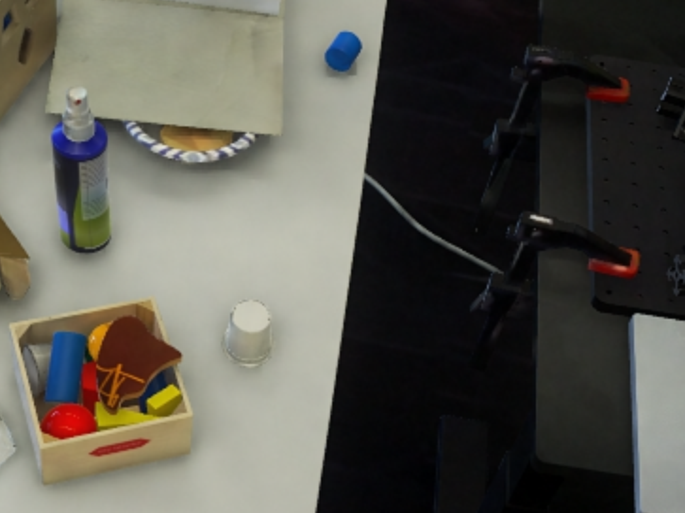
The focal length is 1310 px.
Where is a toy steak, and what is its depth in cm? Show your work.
Pixel: (119, 361)
Opposite edges: (96, 384), (153, 335)
Apparent size = sqrt((153 - 96)^2 + (384 - 335)^2) = 75 px
True size ≈ 6.8 cm
Depth = focal length * true size / apparent size = 1310 * 6.8 / 75 = 118.8 cm
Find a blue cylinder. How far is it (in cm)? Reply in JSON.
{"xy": [72, 346], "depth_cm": 112.2}
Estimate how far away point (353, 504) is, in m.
2.00
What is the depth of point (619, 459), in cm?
101.4
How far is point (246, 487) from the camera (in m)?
1.14
